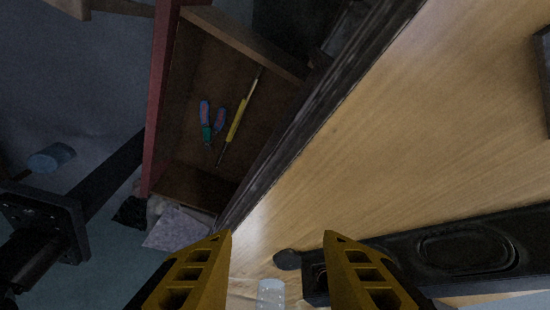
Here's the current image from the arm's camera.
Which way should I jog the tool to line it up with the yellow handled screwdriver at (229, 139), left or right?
Left
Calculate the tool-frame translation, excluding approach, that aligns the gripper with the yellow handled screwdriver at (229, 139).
Left by 12 cm and down by 9 cm
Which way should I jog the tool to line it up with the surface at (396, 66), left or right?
Right
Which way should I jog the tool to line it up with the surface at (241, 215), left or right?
Left
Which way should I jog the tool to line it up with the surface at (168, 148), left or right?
Left
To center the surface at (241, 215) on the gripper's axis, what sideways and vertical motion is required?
Left by 5 cm and down by 10 cm
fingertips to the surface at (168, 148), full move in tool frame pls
Left by 26 cm, down by 10 cm and forward by 32 cm
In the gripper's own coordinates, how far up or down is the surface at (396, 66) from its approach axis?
Up by 10 cm
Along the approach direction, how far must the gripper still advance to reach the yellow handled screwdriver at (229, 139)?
35 cm
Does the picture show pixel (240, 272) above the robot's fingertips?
No
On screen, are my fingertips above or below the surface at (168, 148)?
Below
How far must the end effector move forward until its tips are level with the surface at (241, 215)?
11 cm
